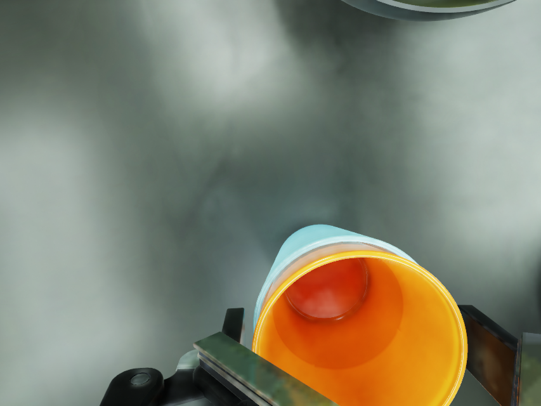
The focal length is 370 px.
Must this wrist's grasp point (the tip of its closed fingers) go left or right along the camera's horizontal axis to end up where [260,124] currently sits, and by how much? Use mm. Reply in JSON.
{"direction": "left", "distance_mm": 38}

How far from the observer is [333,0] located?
216mm

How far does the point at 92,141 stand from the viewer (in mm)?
225

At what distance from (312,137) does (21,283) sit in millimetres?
206

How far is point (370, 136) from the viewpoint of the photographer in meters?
0.227

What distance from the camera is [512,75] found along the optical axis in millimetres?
223

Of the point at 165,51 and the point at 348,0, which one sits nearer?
the point at 348,0

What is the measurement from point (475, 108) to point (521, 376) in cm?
18.1

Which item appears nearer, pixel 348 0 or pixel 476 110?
pixel 348 0

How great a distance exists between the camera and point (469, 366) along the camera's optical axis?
0.141 metres

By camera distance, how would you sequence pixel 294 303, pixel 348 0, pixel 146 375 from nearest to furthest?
1. pixel 146 375
2. pixel 348 0
3. pixel 294 303

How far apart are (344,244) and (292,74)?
11.8 centimetres

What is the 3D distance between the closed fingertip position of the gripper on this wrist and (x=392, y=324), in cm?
3.4

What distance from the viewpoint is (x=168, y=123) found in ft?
0.736

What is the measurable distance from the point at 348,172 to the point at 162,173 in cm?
11.4

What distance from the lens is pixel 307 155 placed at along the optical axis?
0.228 meters

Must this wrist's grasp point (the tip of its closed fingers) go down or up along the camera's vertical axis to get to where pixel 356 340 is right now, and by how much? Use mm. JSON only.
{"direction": "down", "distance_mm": 22}

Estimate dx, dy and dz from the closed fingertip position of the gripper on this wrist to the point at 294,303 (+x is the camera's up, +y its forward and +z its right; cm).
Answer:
(-0.8, 4.9, -1.8)

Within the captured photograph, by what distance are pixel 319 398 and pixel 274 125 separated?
170 mm

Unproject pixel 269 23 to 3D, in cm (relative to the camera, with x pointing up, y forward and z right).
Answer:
(10.5, 21.7, 0.0)

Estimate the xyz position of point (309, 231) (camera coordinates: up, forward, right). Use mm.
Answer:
(-15, 198, 20)

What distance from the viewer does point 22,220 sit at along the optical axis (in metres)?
0.231

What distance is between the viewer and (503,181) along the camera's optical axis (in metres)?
0.231

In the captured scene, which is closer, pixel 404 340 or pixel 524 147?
pixel 404 340

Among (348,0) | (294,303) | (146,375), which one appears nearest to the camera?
(146,375)

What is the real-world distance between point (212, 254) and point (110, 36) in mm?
143

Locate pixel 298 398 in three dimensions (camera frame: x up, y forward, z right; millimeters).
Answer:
(-42, 80, 6)
